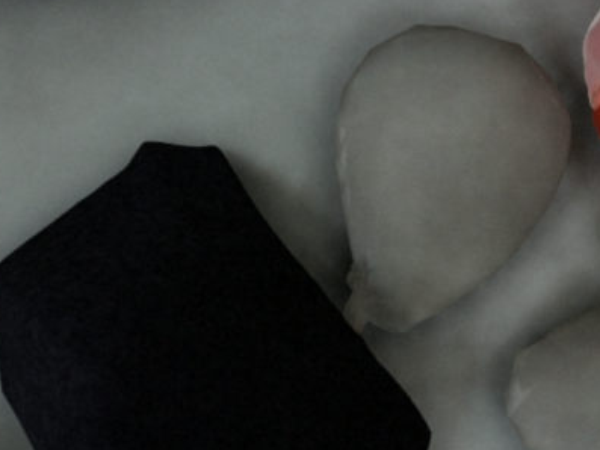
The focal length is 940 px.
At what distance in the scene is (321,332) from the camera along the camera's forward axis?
0.523ft

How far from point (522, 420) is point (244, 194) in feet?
0.239

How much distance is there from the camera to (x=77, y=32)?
19.5 cm

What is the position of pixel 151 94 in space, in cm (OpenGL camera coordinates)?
(-3.1, 2.7, -19.7)

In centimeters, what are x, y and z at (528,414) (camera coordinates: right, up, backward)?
(4.6, -3.8, -19.2)

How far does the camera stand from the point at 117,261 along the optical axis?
0.171 metres

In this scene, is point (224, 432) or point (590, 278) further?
point (590, 278)

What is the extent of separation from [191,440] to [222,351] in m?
0.015

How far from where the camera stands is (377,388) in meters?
0.164

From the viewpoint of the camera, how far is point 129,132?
0.195 meters

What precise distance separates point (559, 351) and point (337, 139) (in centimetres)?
6.3

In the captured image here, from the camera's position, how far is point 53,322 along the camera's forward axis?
159 millimetres

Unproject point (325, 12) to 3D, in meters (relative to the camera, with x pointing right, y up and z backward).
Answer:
(0.005, 0.046, -0.208)

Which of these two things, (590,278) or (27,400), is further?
(590,278)

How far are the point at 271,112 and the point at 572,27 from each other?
0.074 m

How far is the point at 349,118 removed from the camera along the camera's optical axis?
0.605 feet

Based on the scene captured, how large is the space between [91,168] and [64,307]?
0.041 metres

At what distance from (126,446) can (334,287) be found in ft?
0.221

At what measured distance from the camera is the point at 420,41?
0.180m

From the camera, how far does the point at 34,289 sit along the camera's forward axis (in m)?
0.167

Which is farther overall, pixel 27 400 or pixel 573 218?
pixel 573 218
